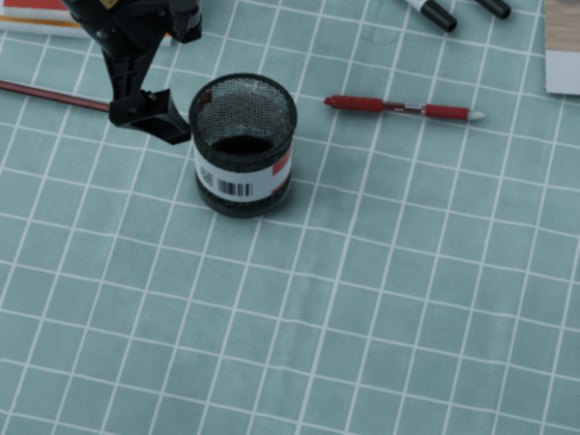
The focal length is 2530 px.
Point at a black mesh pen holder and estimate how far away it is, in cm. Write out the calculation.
Position in the image: (220, 174)
Edge pixels: (243, 72), (243, 218)
Size in pixels = 218 - 72 = 146 px
True size: about 12.8 cm
Distance from the camera = focal length * true size / size in pixels = 2530 * 12.8 / 146 = 221.8 cm
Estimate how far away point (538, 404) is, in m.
2.097
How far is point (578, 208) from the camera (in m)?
2.210
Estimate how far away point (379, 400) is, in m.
2.101
